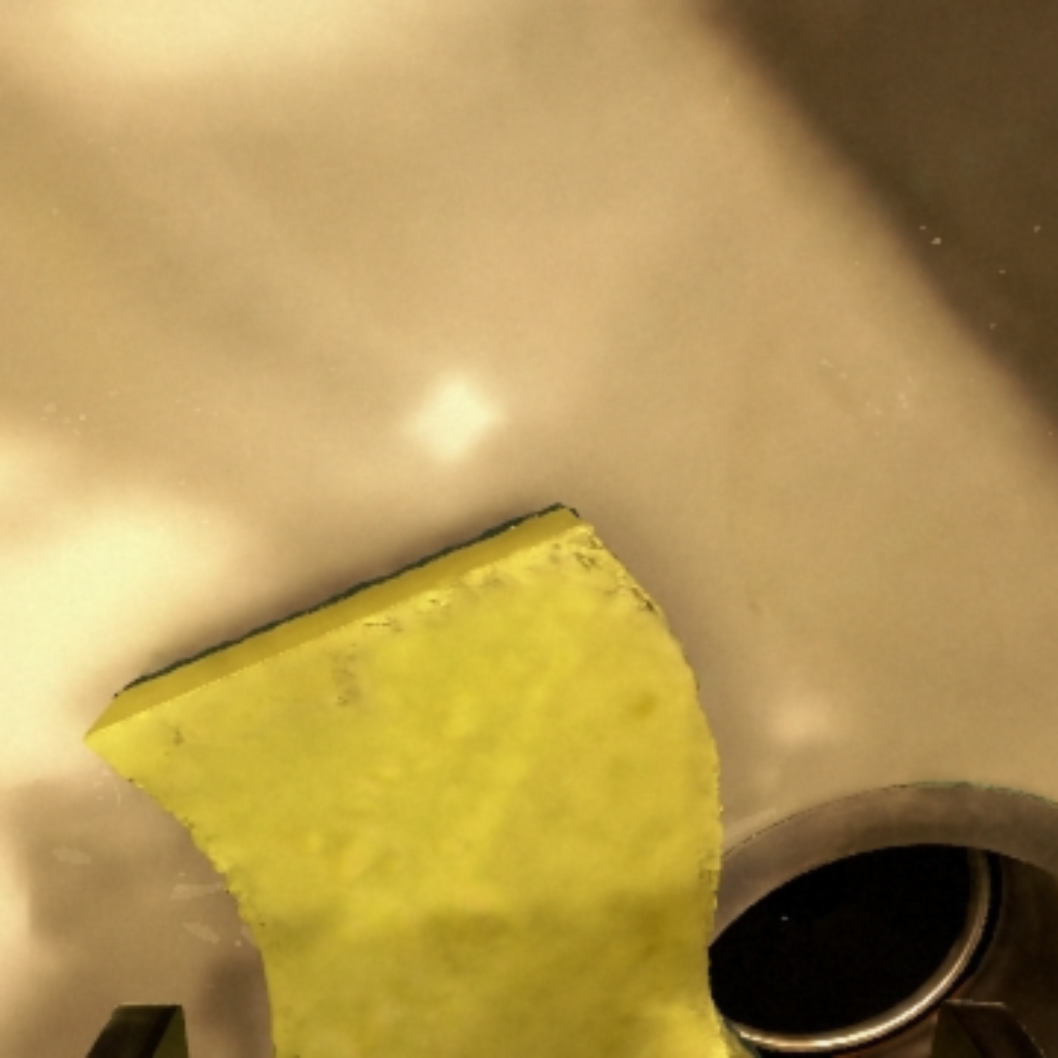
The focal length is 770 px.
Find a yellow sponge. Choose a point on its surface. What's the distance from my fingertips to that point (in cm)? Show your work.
Where the fingertips would meet: pixel (548, 980), depth ≈ 10.3 cm
Yellow sponge: pixel (506, 724), depth ≈ 10.3 cm
Forward = object depth − fingertip depth = 10.3 − 10.3 = 0.0 cm
Right of the fingertips ≈ -0.6 cm
Down from the fingertips ≈ -3.4 cm
Straight-line distance = √(forward² + right² + down²) = √(0.0² + (-0.6)² + (-3.4)²) = 3.5 cm
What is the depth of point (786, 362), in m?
0.112
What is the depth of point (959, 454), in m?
0.117
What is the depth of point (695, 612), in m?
0.122
